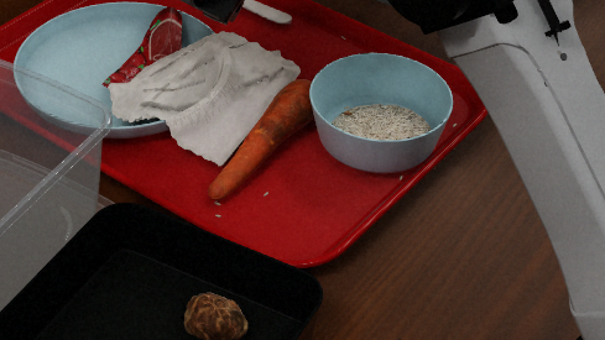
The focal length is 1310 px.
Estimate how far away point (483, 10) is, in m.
0.686
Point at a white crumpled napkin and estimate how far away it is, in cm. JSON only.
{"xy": [201, 119], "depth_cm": 109.4}
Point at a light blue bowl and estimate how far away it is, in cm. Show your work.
Location: (410, 74)
Opposite edges: (313, 113), (450, 113)
Apparent size = 450 - 313 = 137 px
Real size ~ 11.8 cm
Depth = focal length * real size / apparent size = 1310 * 11.8 / 137 = 112.8 cm
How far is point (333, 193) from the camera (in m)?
1.054
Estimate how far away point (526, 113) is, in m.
0.705
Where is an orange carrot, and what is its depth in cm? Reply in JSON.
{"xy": [290, 106], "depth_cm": 109.4}
